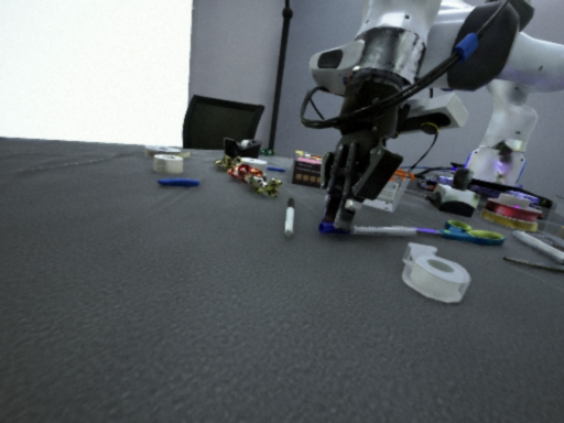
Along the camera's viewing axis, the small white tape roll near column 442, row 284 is 21.7 cm out.
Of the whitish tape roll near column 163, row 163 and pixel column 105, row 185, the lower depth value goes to pixel column 105, row 185.
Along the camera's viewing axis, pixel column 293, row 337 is 15.7 cm out.
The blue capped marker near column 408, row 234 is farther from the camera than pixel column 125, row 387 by 25.6 cm.
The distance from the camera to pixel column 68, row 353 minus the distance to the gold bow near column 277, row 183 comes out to -34.0 cm.
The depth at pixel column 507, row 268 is 32.7 cm.
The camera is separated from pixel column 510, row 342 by 19.0 cm.
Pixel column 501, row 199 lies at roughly 57.8 cm from the camera.
